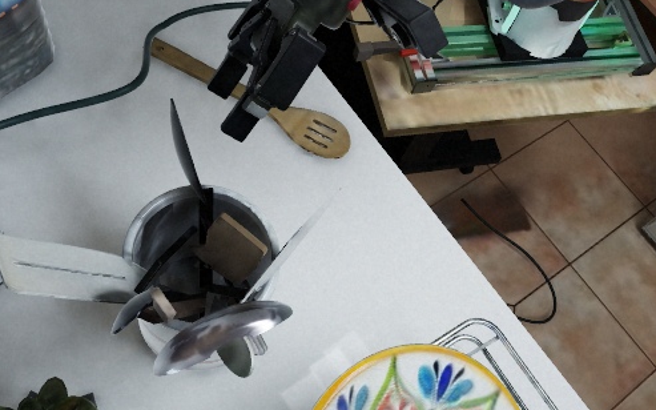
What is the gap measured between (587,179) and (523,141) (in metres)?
0.232

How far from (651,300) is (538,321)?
38.9 centimetres

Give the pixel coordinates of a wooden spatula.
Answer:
(229, 240)

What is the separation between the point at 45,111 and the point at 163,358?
38.9 cm

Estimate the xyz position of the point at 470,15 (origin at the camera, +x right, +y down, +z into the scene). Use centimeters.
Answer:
(27.7, -36.9, 133.3)

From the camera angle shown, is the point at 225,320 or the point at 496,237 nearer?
the point at 225,320

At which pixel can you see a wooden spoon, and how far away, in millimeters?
(296, 123), 883 millimeters

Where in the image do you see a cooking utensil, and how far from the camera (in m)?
[221,289], 0.654 m

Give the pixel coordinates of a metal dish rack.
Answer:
(498, 370)

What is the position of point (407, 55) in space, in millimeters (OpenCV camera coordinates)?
(140, -262, 1198)

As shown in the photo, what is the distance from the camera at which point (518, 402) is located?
27.32 inches

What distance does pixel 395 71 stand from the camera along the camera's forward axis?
1237mm

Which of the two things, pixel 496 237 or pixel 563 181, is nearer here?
pixel 496 237

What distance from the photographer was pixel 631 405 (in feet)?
6.102

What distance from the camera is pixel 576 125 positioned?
225.5 cm

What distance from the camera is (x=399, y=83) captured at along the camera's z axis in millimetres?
1227

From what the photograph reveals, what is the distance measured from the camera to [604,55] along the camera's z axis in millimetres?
1292

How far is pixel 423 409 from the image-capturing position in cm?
65.4

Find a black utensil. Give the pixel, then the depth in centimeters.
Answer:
(185,237), 60.6 centimeters

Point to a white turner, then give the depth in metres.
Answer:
(23, 281), 0.474 metres

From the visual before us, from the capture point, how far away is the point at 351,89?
1.850 metres

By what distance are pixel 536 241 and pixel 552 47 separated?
925 millimetres

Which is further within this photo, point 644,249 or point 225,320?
point 644,249
